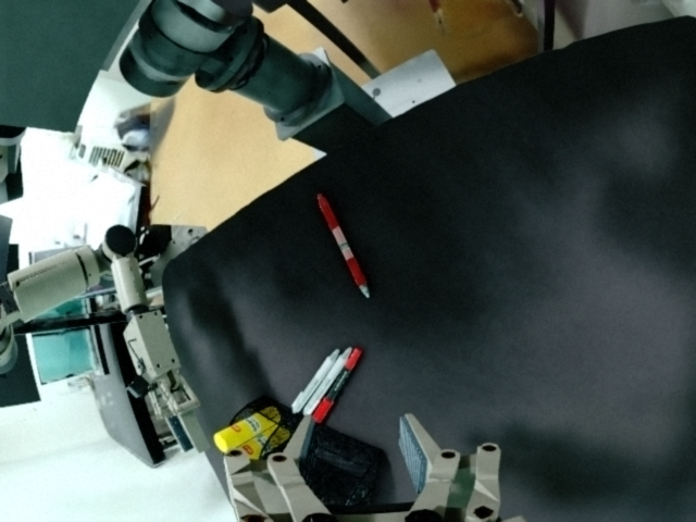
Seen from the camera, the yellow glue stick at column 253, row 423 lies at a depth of 39.9 cm.
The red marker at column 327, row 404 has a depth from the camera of 38.3 cm.
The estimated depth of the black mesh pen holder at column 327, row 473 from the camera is 38.6 cm.
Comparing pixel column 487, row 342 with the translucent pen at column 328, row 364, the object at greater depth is the translucent pen at column 328, row 364.
